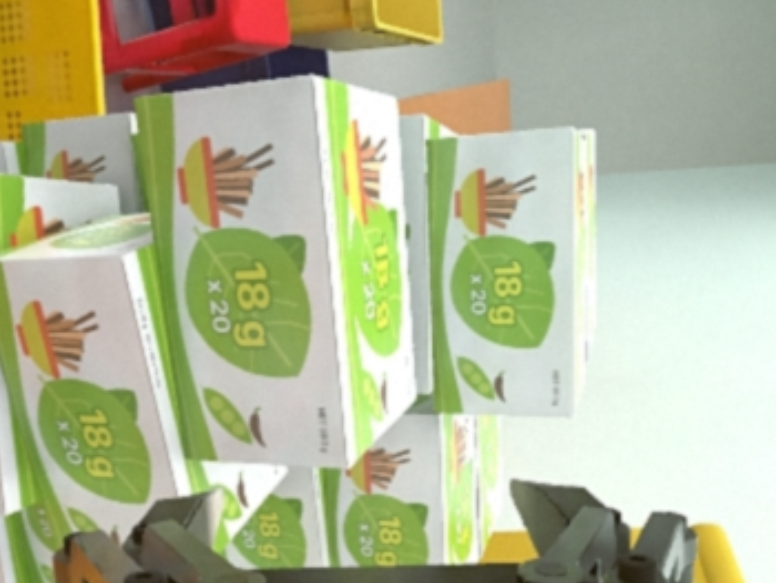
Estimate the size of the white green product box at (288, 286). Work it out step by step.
Real size: about 13.8 cm
Endpoints: (262, 82), (312, 467)
Size in pixels = sqrt((312 - 262)^2 + (467 - 82)^2) = 388 px
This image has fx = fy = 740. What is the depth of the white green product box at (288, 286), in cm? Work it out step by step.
Depth = focal length * real size / size in pixels = 740 * 13.8 / 388 = 26.3 cm
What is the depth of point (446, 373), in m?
0.385
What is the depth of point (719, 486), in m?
1.640
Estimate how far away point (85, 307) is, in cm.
27.6
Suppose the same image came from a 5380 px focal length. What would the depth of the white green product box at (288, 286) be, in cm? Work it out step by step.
Depth = focal length * real size / size in pixels = 5380 * 13.8 / 388 = 191.4 cm
